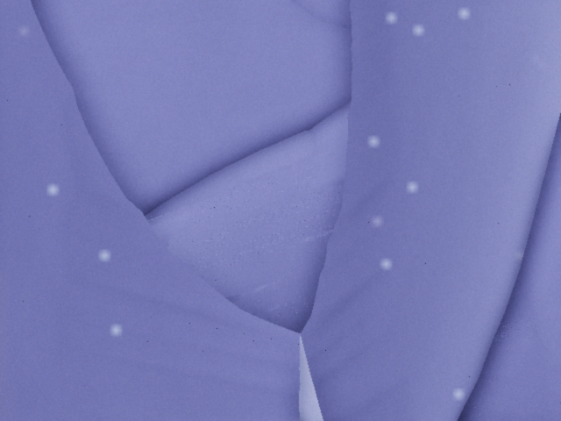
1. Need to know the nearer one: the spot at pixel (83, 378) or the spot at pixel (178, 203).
The spot at pixel (83, 378)
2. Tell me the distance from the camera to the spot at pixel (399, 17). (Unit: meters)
0.020 m
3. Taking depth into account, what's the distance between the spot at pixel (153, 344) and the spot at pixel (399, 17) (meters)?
0.013 m
